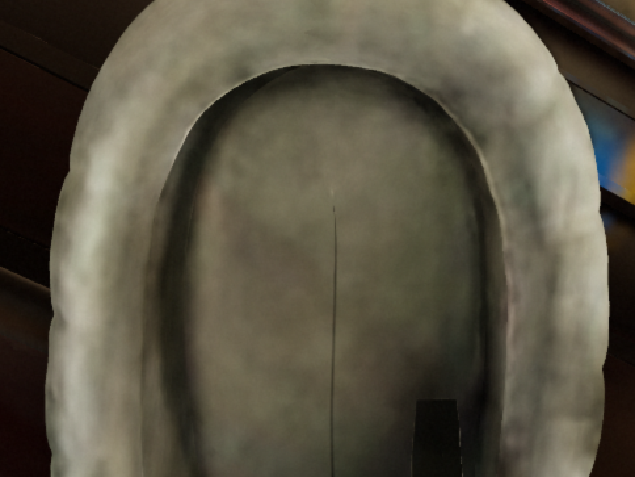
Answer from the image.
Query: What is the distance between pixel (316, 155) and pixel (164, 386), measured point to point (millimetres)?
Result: ~48 millimetres
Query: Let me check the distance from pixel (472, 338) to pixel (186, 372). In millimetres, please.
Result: ~51 millimetres
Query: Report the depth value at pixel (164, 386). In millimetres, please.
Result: ~169 millimetres
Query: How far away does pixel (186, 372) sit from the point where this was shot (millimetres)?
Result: ~175 millimetres
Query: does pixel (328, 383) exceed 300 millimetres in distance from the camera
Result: No
